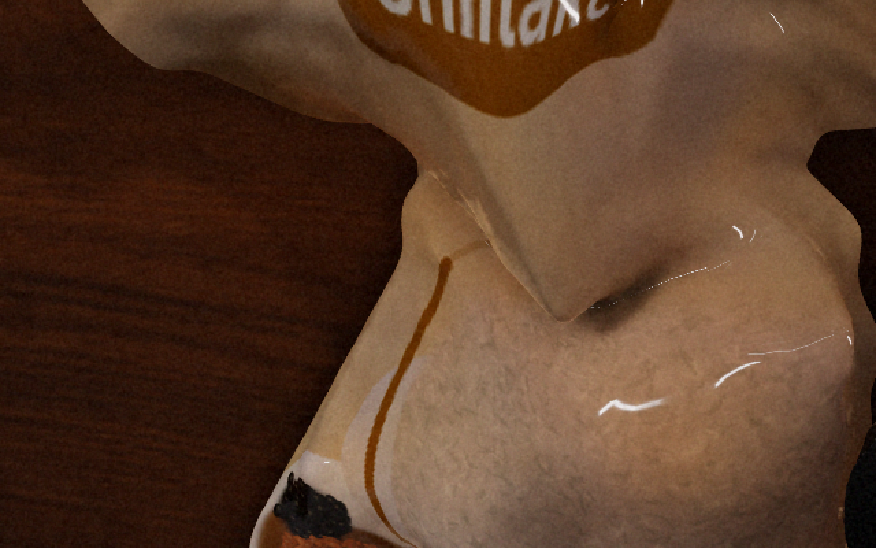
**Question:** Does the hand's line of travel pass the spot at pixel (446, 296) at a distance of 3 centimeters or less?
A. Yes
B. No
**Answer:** A

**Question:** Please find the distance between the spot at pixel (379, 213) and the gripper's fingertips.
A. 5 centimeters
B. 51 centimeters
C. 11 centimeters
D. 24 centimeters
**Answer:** C

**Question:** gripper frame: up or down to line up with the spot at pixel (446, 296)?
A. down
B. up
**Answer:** A

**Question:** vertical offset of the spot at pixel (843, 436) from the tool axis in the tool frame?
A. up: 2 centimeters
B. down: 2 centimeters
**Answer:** B

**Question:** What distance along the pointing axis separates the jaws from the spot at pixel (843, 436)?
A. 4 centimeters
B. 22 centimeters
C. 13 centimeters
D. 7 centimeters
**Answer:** A

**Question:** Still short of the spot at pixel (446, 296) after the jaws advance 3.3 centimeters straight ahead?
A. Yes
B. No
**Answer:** A

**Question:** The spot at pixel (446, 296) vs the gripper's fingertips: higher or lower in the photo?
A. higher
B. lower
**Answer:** A

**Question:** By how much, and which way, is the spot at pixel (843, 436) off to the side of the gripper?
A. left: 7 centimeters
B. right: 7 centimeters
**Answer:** B

